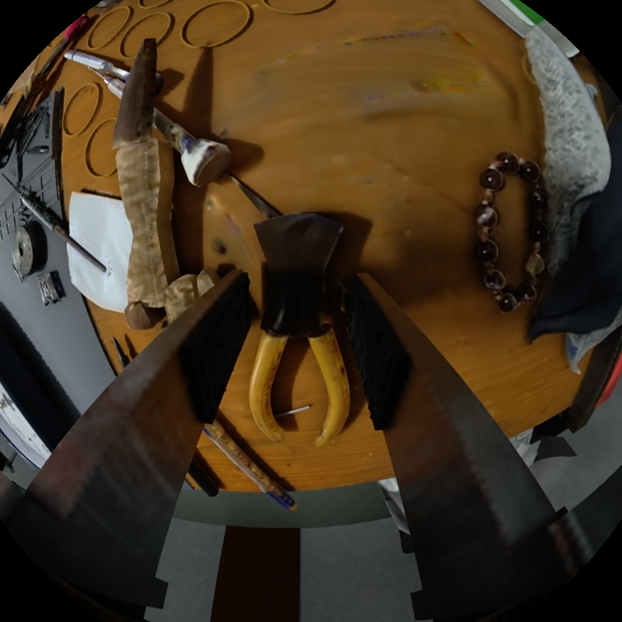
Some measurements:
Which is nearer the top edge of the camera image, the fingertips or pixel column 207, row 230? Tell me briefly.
Pixel column 207, row 230 is closer to the top edge than the fingertips.
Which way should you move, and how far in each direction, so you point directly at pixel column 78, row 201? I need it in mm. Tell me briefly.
Correction is 108 millimeters left and 52 millimeters up.
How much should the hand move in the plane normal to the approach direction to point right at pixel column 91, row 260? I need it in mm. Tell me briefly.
The gripper should go 102 millimeters left and 21 millimeters up.
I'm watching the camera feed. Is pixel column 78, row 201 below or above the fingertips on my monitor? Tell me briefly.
In the photo, pixel column 78, row 201 is above the fingertips.
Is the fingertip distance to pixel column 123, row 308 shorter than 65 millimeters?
No
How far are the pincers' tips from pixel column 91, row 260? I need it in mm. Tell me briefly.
That's about 104 millimeters.
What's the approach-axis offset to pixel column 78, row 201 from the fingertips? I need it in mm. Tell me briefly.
Something like 8 millimeters.
